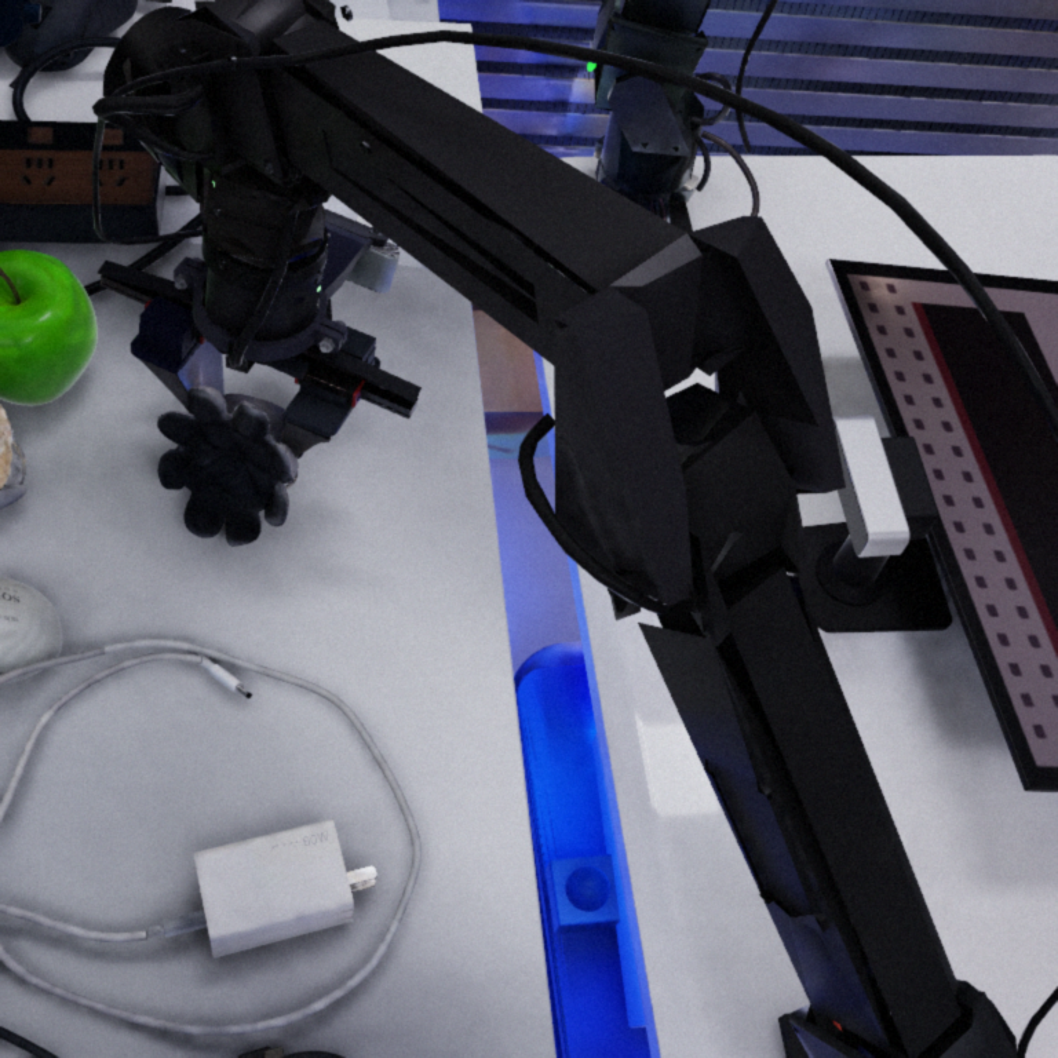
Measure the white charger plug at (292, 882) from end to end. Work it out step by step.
Real size ≈ 6.5 cm
Edges: (203, 905), (345, 870)
Size in the image = √((345 - 203)² + (905 - 870)²) = 146 px
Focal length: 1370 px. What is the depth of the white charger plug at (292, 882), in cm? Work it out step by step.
Distance from the camera = focal length · real size / size in the image = 1370 · 6.5 / 146 = 61.0 cm
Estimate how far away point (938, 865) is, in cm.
71.4
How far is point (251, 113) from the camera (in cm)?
52.2
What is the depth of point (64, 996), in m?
0.620
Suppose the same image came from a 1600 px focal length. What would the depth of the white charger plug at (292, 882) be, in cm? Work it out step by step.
Distance from the camera = focal length · real size / size in the image = 1600 · 6.5 / 146 = 71.2 cm
